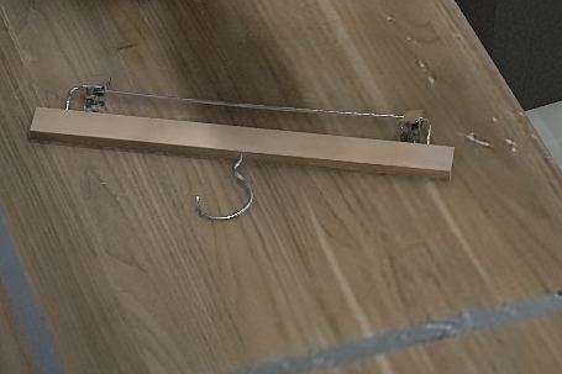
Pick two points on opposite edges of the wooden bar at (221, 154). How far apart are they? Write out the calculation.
Real size ≈ 34.5 cm
Endpoints: (29, 133), (440, 178)
Apparent size = √((440 - 29)² + (178 - 133)²) = 413 px
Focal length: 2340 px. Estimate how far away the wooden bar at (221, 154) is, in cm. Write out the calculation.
Depth = focal length · real size / apparent size = 2340 · 34.5 / 413 = 195.5 cm
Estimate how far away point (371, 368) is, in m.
1.793
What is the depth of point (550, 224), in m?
1.918
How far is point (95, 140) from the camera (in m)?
1.956
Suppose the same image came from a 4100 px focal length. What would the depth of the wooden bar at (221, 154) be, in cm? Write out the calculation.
Depth = focal length · real size / apparent size = 4100 · 34.5 / 413 = 342.5 cm
